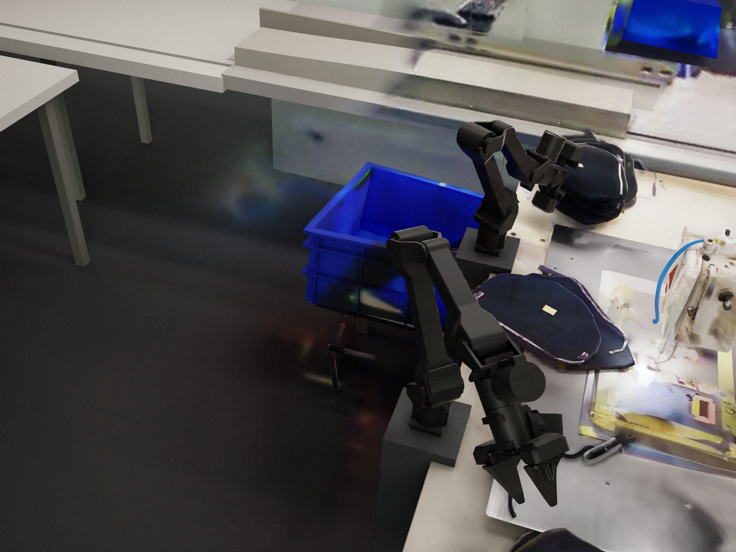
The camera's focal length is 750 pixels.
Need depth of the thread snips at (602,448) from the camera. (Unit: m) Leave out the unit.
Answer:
1.39
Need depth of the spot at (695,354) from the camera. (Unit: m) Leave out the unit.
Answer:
1.61
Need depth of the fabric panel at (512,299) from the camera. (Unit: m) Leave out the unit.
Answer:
1.70
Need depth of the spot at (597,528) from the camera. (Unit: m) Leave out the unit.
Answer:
1.27
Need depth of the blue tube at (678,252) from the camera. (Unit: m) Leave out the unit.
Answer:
1.41
